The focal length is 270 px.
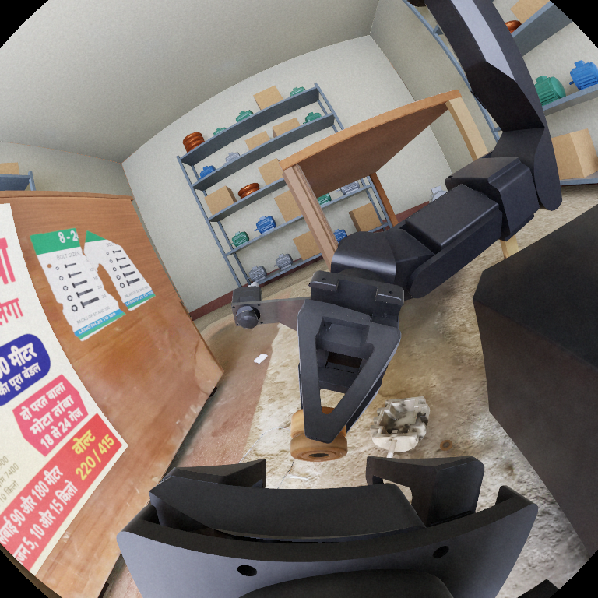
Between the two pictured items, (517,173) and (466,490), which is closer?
(466,490)

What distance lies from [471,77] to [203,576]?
0.478m

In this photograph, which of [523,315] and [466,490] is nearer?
[466,490]

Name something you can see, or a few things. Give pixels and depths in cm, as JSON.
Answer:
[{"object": "brown round spacer", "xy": [297, 443], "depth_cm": 13.3}, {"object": "grey notched open casing", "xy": [400, 413], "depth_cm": 47.7}]

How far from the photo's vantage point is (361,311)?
0.189m

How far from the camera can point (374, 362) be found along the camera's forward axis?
0.148 meters

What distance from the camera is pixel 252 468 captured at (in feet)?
0.318

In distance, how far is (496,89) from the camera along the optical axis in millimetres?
208

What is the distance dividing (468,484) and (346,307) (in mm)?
143

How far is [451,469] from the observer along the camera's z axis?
62 millimetres

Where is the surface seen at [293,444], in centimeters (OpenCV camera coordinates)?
(-0.3, 8.2, 13.5)

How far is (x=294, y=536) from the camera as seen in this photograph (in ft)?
0.141

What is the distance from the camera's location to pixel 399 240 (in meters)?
0.263

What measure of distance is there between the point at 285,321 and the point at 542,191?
1.199 feet

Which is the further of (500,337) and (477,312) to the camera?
(477,312)

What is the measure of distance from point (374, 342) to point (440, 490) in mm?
99

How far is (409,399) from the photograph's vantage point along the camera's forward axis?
1.513ft

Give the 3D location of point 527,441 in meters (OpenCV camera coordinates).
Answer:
(0.284, 0.178, 0.214)
